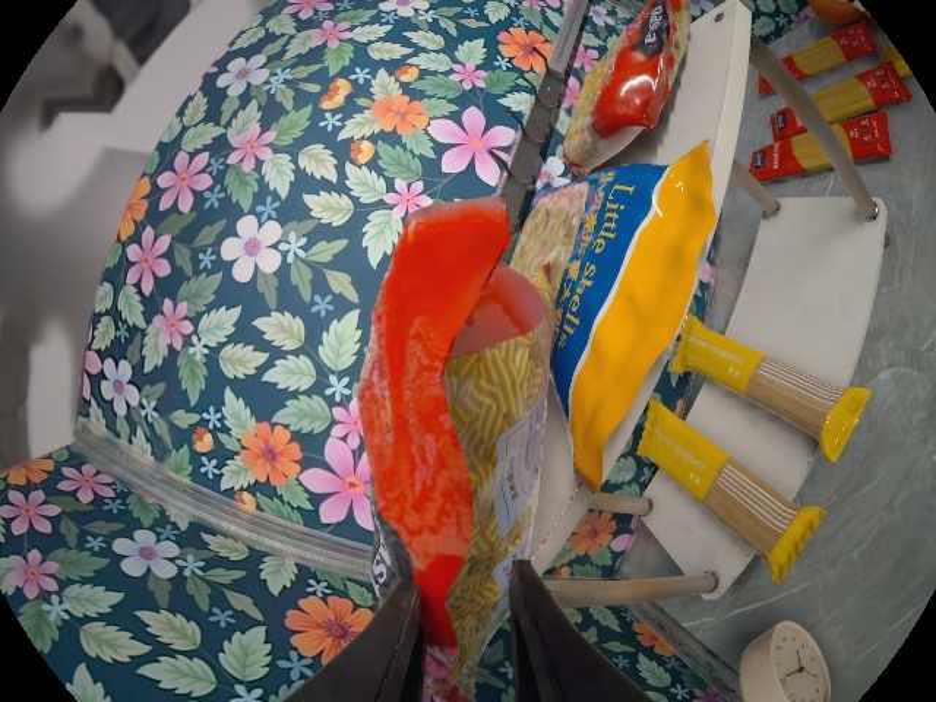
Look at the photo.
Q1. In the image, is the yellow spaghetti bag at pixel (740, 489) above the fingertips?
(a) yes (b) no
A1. a

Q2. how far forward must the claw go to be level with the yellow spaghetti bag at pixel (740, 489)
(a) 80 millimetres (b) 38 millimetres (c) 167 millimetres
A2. c

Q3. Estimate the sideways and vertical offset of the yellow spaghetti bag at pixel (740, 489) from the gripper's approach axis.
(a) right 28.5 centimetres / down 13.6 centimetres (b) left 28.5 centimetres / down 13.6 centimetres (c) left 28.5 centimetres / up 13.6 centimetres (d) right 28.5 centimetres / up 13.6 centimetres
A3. a

